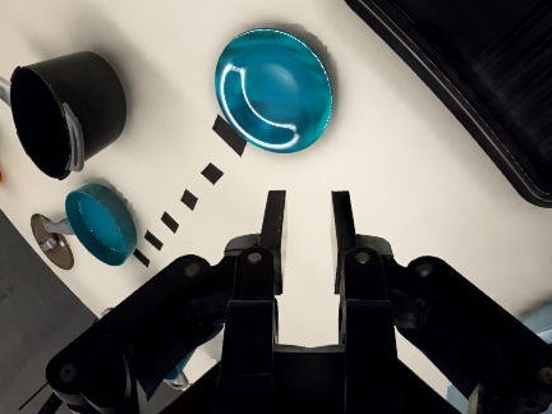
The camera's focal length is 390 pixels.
The straight-line distance between the black pot at [46, 113] and the shiny teal disc at [256, 65] is 259 mm.
Along the camera's viewing axis, the shiny teal disc at [256, 65] is 295 mm out.
Along the camera's viewing axis, the black pot at [46, 113] is 383 mm out.
The estimated depth of the teal frying pan at [107, 235] from the camera is 511 mm.
The z-distance from the camera to the spot at pixel [395, 100] is 271 mm.
